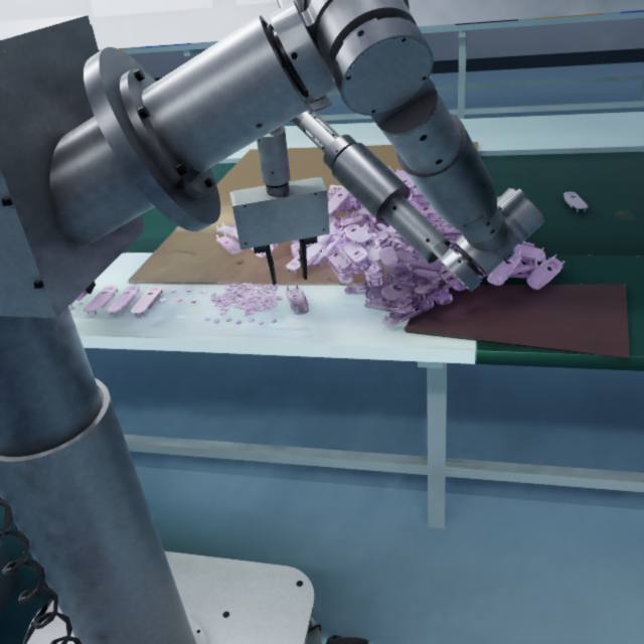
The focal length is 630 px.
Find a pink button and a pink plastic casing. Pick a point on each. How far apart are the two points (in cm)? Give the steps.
Pink button: pixel (259, 300), depth ≈ 113.4 cm
Pink plastic casing: pixel (298, 304), depth ≈ 111.4 cm
Difference across the image ≈ 7.2 cm
Depth difference = 113.4 - 111.4 = 2.0 cm
Straight-line distance = sqrt(difference across the image^2 + depth difference^2) = sqrt(7.2^2 + 2.0^2) = 7.5 cm
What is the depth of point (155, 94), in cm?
51.1
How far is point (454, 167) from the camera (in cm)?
56.8
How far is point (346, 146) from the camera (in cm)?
84.7
